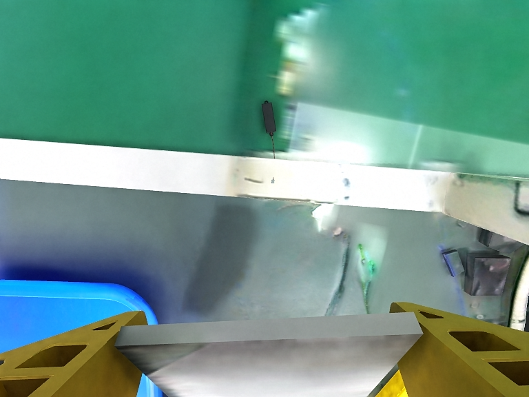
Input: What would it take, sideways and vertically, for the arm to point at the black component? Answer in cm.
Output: 0.4 centimetres right and 4.9 centimetres up, then it's aligned.
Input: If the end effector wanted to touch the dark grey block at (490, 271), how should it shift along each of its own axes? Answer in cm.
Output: Using the gripper's own axes, the move from the fingertips to the dark grey block at (490, 271) is 21.5 centimetres right, 9.0 centimetres down and 14.0 centimetres forward.
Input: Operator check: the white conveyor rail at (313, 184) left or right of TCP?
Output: Right!
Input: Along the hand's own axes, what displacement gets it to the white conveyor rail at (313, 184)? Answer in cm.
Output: Using the gripper's own axes, the move from the fingertips to the white conveyor rail at (313, 184) is 4.7 centimetres right, 1.3 centimetres down and 17.2 centimetres forward.
